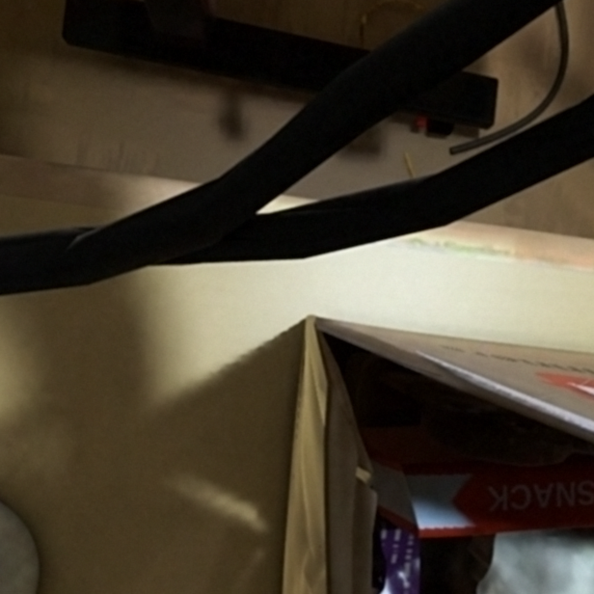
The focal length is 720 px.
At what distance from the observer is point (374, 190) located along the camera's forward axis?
0.220ft

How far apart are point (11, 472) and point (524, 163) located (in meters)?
0.448

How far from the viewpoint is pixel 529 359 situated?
376 mm

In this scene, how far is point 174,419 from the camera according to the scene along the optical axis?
1.482 ft

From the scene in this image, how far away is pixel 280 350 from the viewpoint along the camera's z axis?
1.504 feet

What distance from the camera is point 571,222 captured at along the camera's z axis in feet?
4.135

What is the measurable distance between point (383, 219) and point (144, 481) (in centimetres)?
41.4

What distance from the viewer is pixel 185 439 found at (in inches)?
17.77

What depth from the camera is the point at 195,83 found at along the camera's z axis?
48.88 inches

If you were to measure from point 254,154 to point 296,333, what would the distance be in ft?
1.287

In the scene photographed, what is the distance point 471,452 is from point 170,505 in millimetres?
295

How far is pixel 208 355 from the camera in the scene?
1.496ft

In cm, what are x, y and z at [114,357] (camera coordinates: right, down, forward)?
(-11.0, 3.9, 45.3)

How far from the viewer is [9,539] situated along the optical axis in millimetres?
413

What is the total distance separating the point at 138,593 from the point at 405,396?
0.740 feet

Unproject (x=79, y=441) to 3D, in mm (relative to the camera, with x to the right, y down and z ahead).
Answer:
(-131, 89, 448)

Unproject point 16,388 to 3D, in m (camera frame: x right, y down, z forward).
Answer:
(-0.166, 0.057, 0.449)
